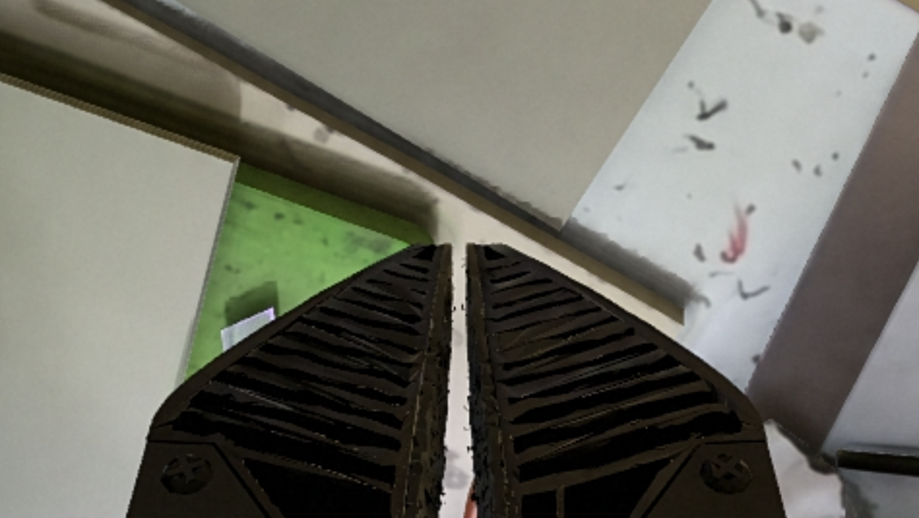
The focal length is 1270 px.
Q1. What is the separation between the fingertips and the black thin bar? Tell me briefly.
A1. The fingertips are 29.2 cm from the black thin bar.

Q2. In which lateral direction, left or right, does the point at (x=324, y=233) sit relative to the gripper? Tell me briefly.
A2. Confirmed: left.

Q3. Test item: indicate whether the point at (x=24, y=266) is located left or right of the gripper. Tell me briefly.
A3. It's left for the point at (x=24, y=266).

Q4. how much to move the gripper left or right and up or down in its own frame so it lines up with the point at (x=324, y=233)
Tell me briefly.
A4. The gripper should go 4.3 cm left and 11.9 cm down.

